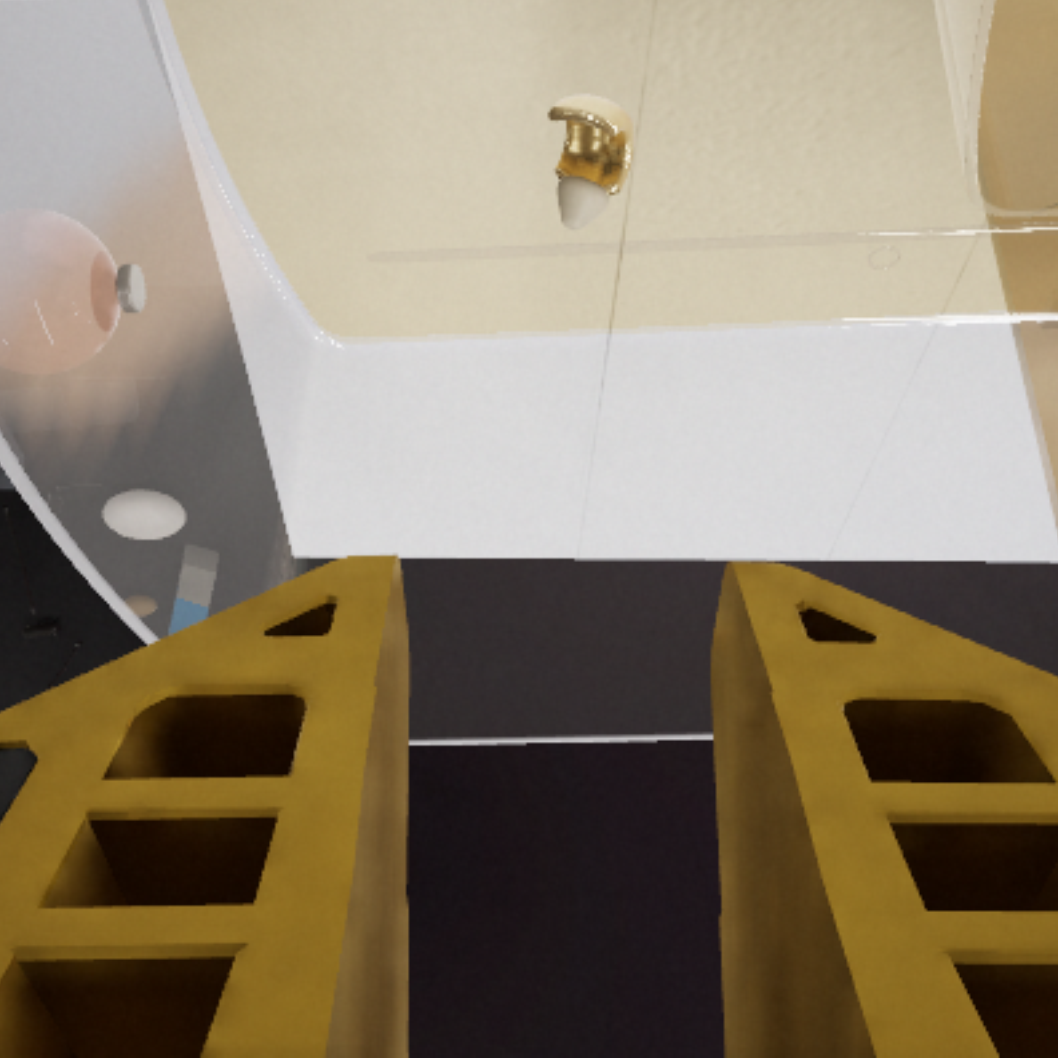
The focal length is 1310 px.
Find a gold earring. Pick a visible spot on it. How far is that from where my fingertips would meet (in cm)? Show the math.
Where the fingertips would meet: pixel (560, 615), depth ~ 10.9 cm
Gold earring: pixel (583, 180), depth ~ 16.0 cm
Forward = object depth - fingertip depth = 16.0 - 10.9 = 5.1 cm
Right of the fingertips ~ 0.5 cm
Down from the fingertips ~ -5.0 cm
Distance = sqrt(forward**2 + right**2 + down**2) = sqrt(5.1**2 + 0.5**2 + (-5.0)**2) = 7.2 cm
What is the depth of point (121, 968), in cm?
6.3
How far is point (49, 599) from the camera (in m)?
1.043
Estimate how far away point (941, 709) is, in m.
0.084
